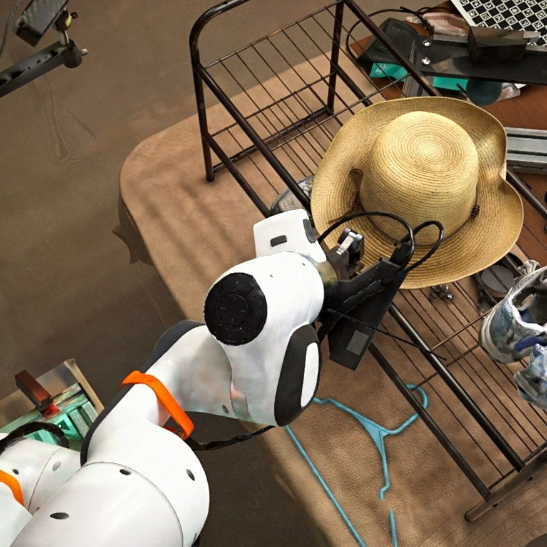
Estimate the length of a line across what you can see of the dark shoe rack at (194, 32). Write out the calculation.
Physical size ≈ 39.4 cm
Edge pixels: (204, 163), (366, 14)
Size in pixels = √((366 - 204)² + (163 - 14)²) = 220 px
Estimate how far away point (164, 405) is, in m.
0.795
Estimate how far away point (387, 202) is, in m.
1.058
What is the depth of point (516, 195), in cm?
114.0
